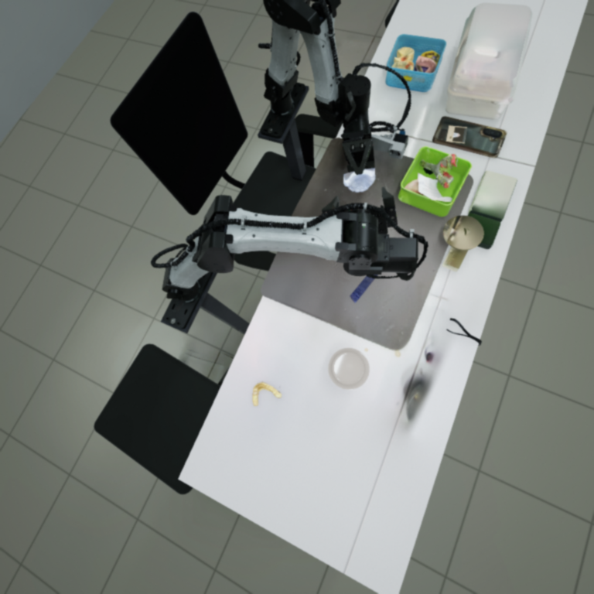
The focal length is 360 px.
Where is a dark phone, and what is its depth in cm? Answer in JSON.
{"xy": [480, 142], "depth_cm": 96.5}
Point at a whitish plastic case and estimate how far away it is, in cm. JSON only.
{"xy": [492, 81], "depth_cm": 89.2}
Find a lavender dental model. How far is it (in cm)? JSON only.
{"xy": [363, 179], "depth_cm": 84.5}
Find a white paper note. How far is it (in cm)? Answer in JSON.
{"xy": [431, 188], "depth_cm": 93.1}
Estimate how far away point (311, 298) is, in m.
0.93
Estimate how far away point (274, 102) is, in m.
1.02
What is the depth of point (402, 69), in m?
1.01
